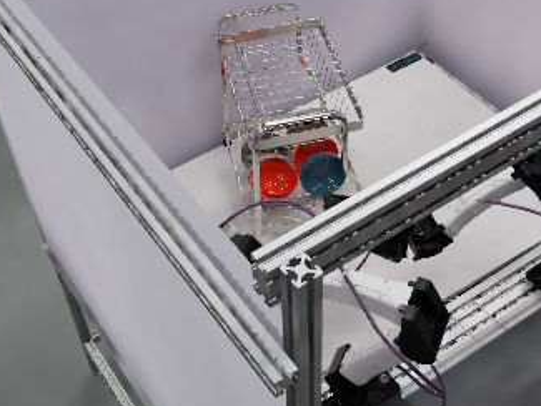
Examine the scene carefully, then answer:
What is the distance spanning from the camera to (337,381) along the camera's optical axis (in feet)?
5.79

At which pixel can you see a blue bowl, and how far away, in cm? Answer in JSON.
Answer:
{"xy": [315, 168], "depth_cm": 221.4}

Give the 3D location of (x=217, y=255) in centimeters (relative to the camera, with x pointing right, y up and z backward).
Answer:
(-6.1, -5.9, -101.7)

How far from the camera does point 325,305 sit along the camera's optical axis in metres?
2.05

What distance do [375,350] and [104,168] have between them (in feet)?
2.45

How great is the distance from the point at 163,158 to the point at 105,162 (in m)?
1.24

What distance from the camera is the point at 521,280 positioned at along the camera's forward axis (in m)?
2.09

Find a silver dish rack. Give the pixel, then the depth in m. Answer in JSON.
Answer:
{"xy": [323, 113], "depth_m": 1.855}

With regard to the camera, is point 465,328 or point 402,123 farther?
point 402,123

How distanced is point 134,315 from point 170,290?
0.39 m

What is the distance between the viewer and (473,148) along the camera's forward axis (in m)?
0.94

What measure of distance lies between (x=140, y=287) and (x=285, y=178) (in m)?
0.79

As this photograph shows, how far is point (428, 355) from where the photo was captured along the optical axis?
1.55 m

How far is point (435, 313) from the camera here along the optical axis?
5.178 ft

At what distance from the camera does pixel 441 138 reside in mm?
2382

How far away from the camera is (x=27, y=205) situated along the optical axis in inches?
130.52

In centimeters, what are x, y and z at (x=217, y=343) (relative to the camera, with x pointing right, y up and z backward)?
(-7.3, -18.9, -121.1)
